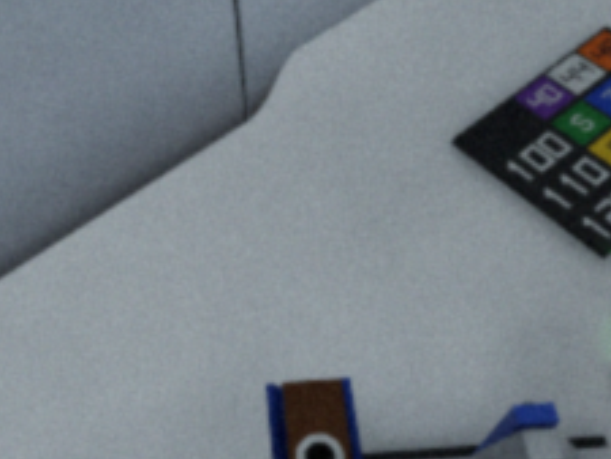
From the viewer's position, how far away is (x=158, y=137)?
0.418 metres

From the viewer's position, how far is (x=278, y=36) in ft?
1.415

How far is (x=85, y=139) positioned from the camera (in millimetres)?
380

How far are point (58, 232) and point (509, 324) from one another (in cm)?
23.2

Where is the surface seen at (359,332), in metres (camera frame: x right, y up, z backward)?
(0.022, -0.045, -0.350)

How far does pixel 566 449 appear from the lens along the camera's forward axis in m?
0.246

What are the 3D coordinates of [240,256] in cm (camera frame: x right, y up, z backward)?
(-3.2, -1.3, -37.0)

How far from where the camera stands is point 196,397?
0.332m

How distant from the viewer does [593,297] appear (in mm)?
361

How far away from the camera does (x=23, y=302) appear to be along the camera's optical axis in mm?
355

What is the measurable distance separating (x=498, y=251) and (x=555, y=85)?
106 millimetres

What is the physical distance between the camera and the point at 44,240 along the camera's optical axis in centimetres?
40.9

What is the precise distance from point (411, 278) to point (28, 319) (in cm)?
17.6

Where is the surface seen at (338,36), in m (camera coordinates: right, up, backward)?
(0.017, 0.111, -0.451)

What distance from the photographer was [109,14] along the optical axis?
33.8 centimetres
